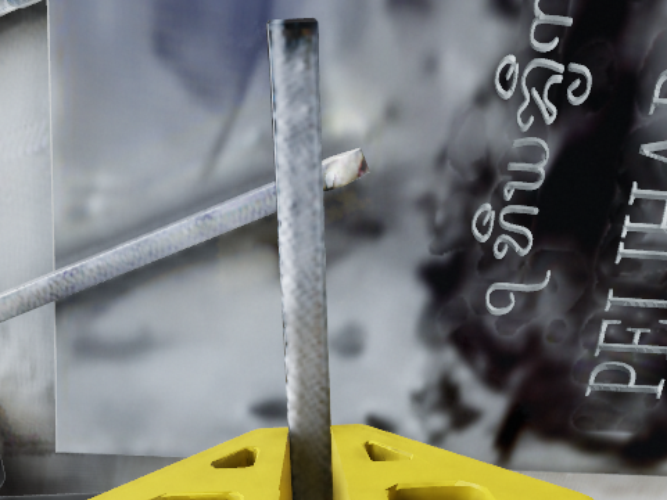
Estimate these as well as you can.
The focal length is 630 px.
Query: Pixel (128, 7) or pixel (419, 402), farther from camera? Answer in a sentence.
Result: Of pixel (128, 7) and pixel (419, 402), the more distant from the viewpoint is pixel (419, 402).
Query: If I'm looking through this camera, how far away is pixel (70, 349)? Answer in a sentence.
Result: Relative to the camera, pixel (70, 349) sits at a depth of 150 millimetres.
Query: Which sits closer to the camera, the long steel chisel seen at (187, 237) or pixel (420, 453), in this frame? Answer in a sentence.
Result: In the comparison between the long steel chisel seen at (187, 237) and pixel (420, 453), the closer to the camera is pixel (420, 453).
